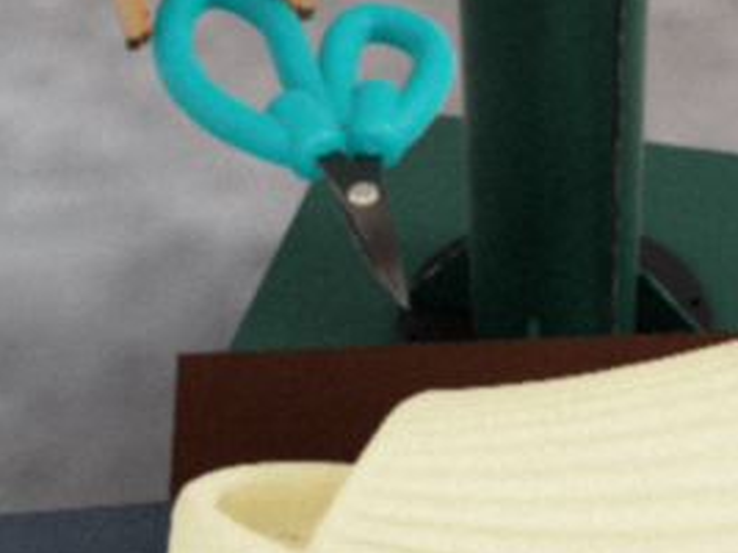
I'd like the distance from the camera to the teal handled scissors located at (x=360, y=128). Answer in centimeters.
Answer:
42.7 cm
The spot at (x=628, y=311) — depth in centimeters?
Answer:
132.3 cm
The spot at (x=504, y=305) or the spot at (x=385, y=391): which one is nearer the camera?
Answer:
The spot at (x=385, y=391)
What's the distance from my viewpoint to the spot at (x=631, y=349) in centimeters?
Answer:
110.3 cm
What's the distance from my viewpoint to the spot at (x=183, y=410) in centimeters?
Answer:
109.3 cm
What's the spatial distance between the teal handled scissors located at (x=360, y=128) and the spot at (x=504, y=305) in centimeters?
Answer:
87.8 cm
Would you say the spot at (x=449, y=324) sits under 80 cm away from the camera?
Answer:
No
